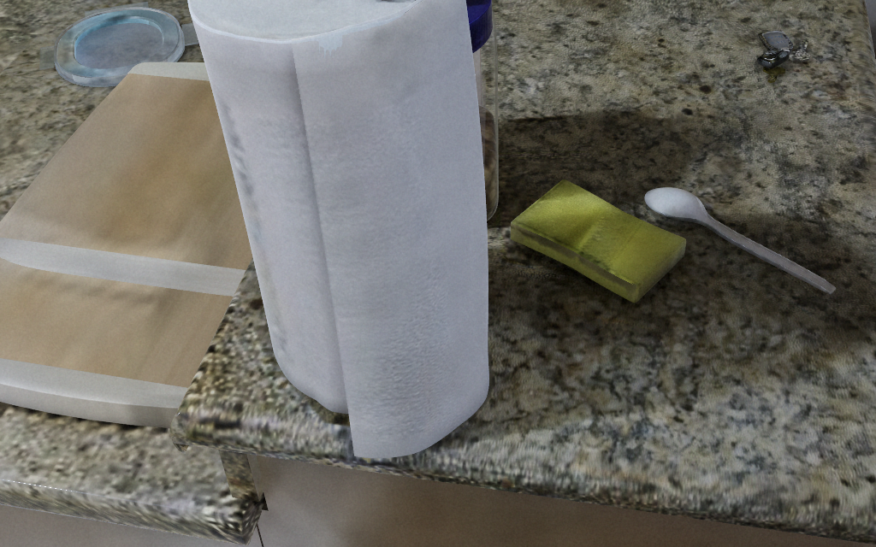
Input: Need the yellow green sponge's length. Use cm.
Output: 11.7 cm
Input: Please identify which of the yellow green sponge and the white paper towel roll is nearest the camera.
Output: The white paper towel roll
Input: Give me the depth of the white plastic spoon. Use cm.
Output: 83.7 cm
